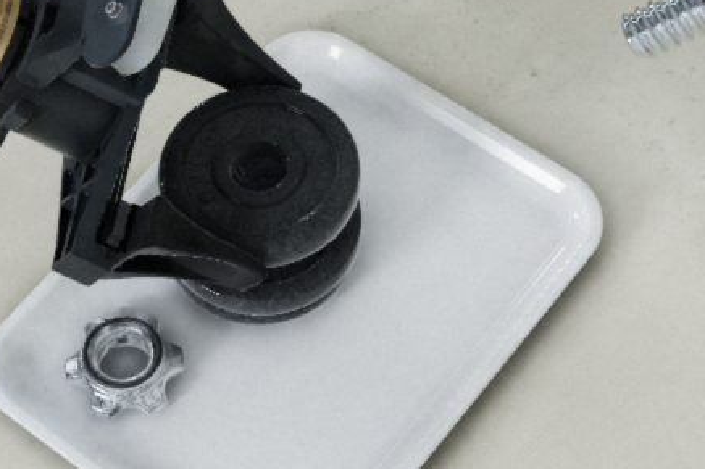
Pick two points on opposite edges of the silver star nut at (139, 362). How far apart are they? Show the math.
Real span ≈ 5.5 cm
Edges: (66, 371), (183, 358)
Span in pixels = √((183 − 66)² + (371 − 358)²) = 118 px
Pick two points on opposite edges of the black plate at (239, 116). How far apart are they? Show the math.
Real span ≈ 9.3 cm
Edges: (182, 118), (350, 217)
Span in pixels = √((350 − 182)² + (217 − 118)²) = 195 px
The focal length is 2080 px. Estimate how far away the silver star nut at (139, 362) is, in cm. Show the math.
Distance = focal length × real span / span in pixels = 2080 × 5.5 / 118 = 96.9 cm
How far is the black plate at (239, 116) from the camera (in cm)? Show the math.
Distance = focal length × real span / span in pixels = 2080 × 9.3 / 195 = 99.2 cm
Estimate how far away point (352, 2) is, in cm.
108.4
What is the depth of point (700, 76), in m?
1.044
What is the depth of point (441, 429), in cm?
93.0
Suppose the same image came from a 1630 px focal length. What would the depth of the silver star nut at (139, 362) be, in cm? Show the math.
Distance = focal length × real span / span in pixels = 1630 × 5.5 / 118 = 76.0 cm
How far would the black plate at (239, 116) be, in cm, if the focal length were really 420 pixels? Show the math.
Distance = focal length × real span / span in pixels = 420 × 9.3 / 195 = 20.0 cm
